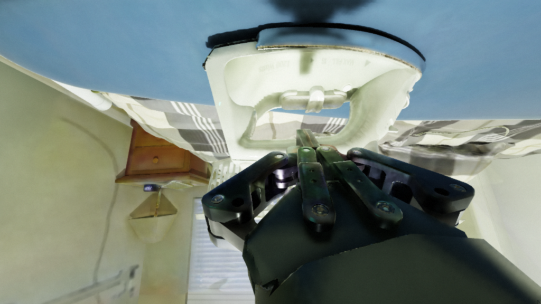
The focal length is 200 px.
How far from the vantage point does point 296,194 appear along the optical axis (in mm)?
93

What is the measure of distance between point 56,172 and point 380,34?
1.863 m

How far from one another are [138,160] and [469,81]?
80.73 inches

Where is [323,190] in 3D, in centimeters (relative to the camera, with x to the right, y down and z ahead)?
(2.2, 1.6, 8.4)

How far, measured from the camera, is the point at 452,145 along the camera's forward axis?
0.683 m

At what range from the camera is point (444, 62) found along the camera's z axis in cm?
24.3

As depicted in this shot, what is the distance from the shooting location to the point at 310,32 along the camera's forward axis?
183 millimetres

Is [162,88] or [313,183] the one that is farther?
[162,88]

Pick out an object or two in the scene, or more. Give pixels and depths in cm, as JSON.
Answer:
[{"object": "white iron", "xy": [378, 62], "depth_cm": 19.7}, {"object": "lamp", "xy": [156, 224], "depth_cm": 175.2}, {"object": "nightstand drawer", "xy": [151, 159], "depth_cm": 172.3}]

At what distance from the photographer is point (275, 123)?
0.485 meters

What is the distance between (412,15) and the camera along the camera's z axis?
0.595 ft

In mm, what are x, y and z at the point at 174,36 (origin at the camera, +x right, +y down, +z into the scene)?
(-96, -115, 197)

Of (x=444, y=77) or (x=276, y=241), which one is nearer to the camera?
(x=276, y=241)

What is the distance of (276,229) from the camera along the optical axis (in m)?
0.075

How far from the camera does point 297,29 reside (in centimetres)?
18.3

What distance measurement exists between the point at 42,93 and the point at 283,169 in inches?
72.91

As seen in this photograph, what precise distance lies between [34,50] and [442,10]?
15.96 inches

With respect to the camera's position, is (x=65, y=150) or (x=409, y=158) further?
(x=65, y=150)
